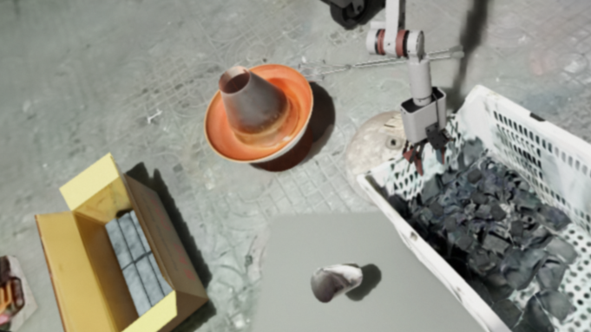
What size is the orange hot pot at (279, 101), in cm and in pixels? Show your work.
True size ~ 31.0 cm
Opposite edges: (258, 66), (258, 165)
Size in the image = 165 - 66 = 99 px
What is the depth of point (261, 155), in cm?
111.5
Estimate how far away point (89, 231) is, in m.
1.148
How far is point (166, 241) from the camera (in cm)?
109.9
